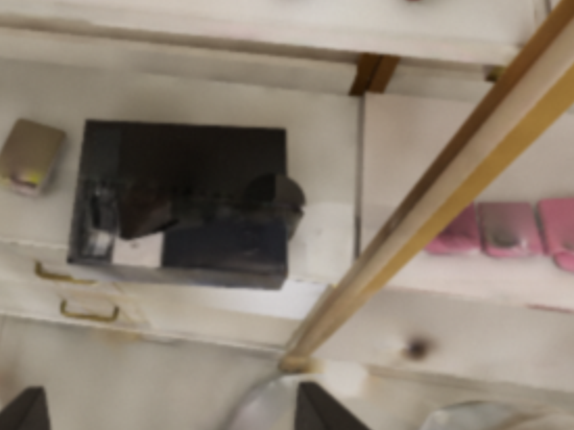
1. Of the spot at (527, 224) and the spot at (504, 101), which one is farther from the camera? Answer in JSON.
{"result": "spot at (527, 224)"}
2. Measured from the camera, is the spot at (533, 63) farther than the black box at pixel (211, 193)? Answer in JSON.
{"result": false}
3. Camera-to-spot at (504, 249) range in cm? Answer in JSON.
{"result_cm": 88.4}
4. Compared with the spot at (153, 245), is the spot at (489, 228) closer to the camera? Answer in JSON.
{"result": false}
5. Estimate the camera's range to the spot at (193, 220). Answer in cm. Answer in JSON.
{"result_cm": 77.9}
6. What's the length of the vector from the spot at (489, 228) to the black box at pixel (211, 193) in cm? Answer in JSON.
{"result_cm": 38.0}
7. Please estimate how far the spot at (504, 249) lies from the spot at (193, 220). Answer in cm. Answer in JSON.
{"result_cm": 41.7}
